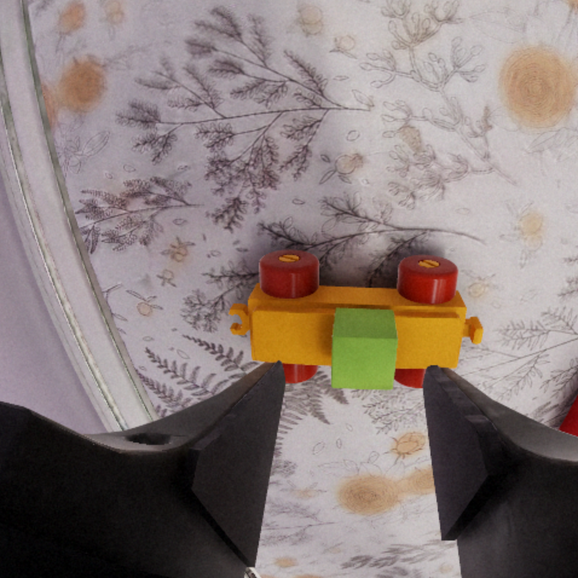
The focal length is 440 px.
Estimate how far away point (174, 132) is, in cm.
19.6
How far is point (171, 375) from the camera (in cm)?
23.8
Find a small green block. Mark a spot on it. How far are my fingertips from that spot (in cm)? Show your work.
Where the fingertips would meet: at (353, 362), depth: about 13.8 cm
Small green block: at (369, 363), depth: about 16.6 cm
Ahead = object depth - fingertip depth = 16.6 - 13.8 = 2.8 cm
Right of the fingertips: about 0.7 cm
Down from the fingertips: about 0.9 cm
Total distance = sqrt(ahead^2 + right^2 + down^2) = sqrt(2.8^2 + 0.7^2 + 0.9^2) = 3.0 cm
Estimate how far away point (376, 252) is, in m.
0.210
